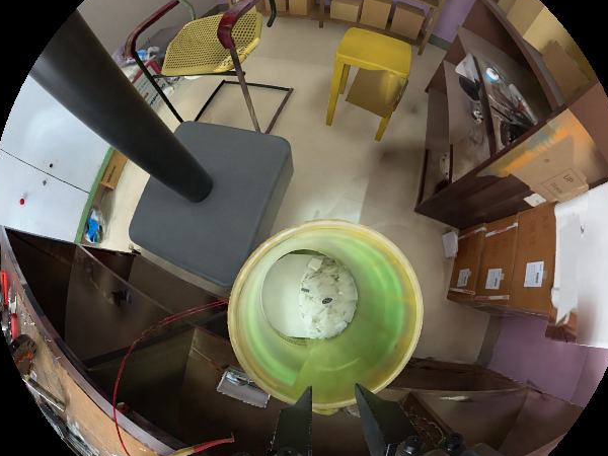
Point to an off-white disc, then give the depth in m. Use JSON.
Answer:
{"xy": [282, 308], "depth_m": 0.531}

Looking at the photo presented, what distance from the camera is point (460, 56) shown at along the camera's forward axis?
30.47 inches

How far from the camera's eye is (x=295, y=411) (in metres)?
0.07

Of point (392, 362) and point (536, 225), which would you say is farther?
point (536, 225)

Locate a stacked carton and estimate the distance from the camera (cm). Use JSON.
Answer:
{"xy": [501, 262], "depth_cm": 59.2}

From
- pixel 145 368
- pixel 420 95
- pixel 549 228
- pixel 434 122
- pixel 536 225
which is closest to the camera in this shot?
pixel 145 368

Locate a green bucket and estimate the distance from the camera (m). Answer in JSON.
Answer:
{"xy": [396, 329], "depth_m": 0.319}

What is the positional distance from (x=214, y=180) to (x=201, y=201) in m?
0.09

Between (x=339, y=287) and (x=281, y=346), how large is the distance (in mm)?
200

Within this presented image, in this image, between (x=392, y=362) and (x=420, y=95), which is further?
(x=420, y=95)

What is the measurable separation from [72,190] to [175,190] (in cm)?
81.9

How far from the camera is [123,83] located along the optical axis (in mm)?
263

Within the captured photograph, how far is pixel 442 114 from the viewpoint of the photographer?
105.2 centimetres

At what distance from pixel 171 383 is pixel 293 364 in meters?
0.33

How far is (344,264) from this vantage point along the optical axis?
541 mm

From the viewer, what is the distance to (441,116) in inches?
41.25

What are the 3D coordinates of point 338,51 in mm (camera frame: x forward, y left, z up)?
(651, -124, 665)

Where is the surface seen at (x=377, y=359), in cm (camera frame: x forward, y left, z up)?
(31.7, -12.2, -22.0)

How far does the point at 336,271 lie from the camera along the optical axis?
0.55 metres

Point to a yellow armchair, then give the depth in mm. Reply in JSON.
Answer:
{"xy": [220, 49], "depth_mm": 611}

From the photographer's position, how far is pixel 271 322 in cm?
53.2
